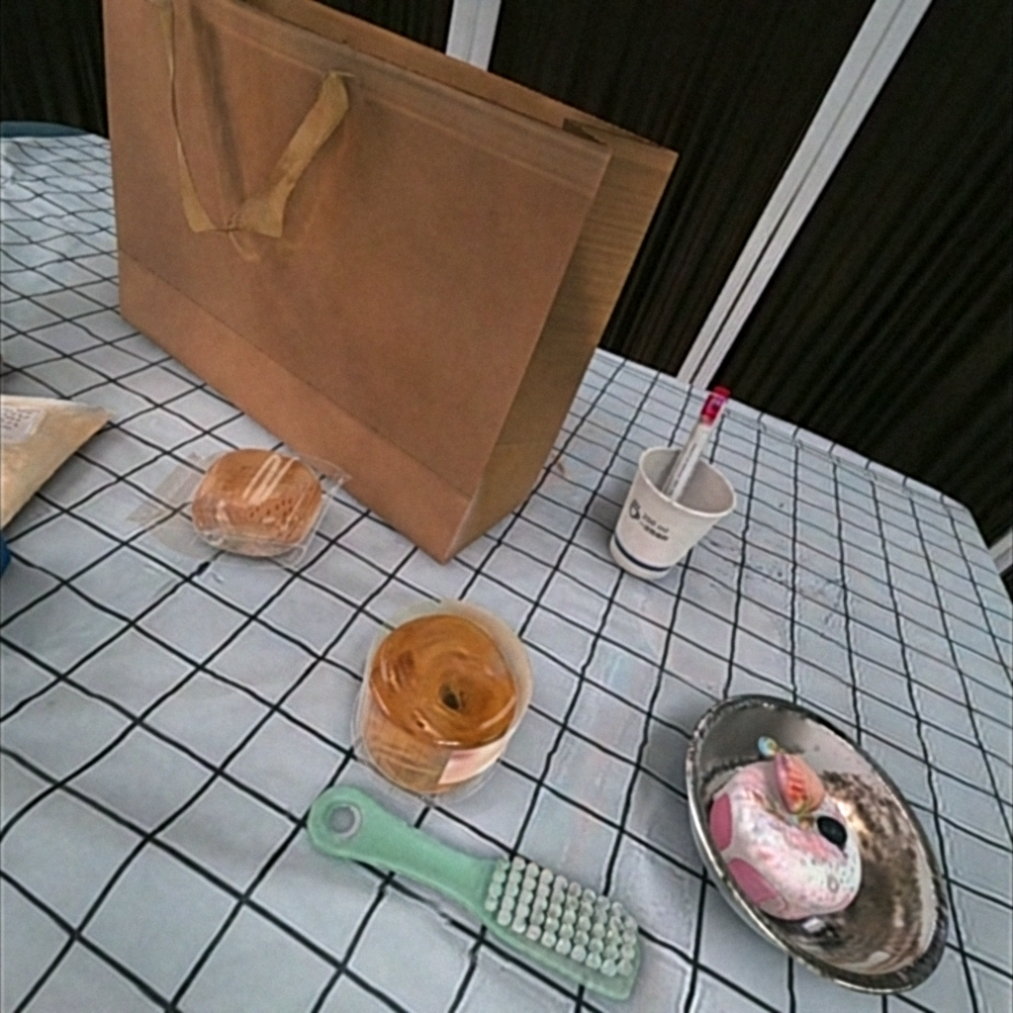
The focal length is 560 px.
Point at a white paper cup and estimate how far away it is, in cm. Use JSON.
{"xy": [653, 534], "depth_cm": 40.9}
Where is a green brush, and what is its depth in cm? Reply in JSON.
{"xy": [554, 913], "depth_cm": 24.7}
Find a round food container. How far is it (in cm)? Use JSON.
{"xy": [458, 699], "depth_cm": 25.7}
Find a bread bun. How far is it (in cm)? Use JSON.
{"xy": [247, 510], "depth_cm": 32.7}
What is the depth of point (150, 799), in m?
0.249
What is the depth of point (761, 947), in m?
0.275
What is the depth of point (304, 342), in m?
0.389
